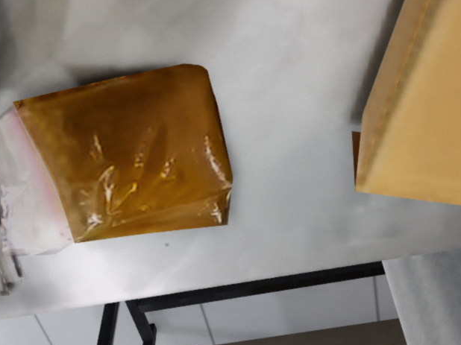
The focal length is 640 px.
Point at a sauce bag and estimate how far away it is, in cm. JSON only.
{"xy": [146, 160], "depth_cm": 27.5}
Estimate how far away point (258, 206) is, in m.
0.309
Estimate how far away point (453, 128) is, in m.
0.220
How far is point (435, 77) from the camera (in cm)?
20.9
